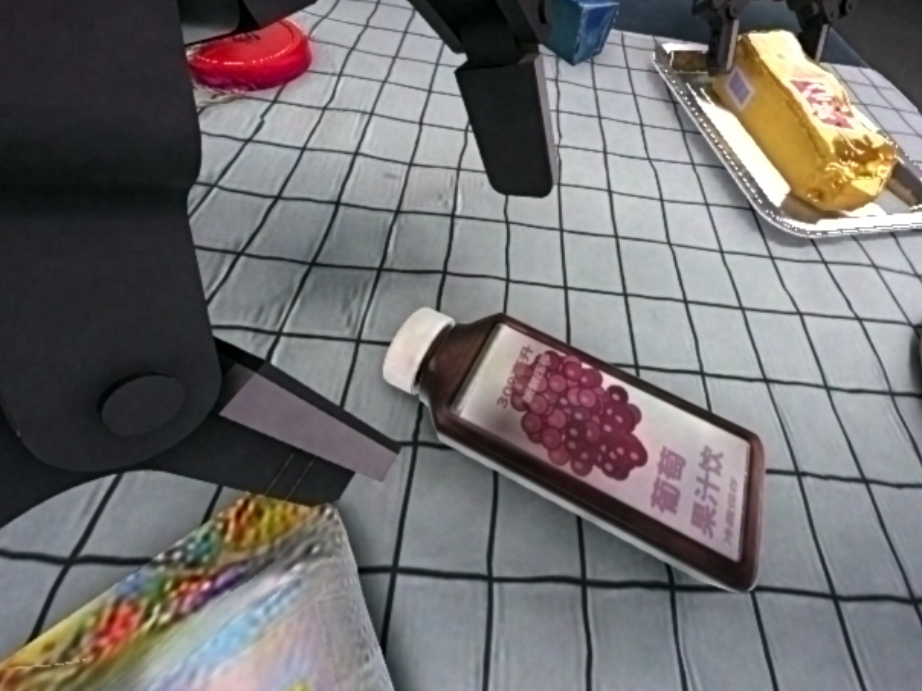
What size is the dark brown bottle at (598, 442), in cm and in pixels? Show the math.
Real span ≈ 13.7 cm
Endpoints: (424, 355), (762, 524)
Span in the image = √((762 − 424)² + (524 − 355)²) = 378 px
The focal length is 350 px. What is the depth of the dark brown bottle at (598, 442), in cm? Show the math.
Distance from the camera = focal length × real span ÷ span in the image = 350 × 13.7 ÷ 378 = 12.7 cm
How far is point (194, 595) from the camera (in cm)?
11.2
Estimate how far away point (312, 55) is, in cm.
29.0
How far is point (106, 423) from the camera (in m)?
0.027
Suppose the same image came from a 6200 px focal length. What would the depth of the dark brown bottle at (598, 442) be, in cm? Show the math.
Distance from the camera = focal length × real span ÷ span in the image = 6200 × 13.7 ÷ 378 = 224.7 cm
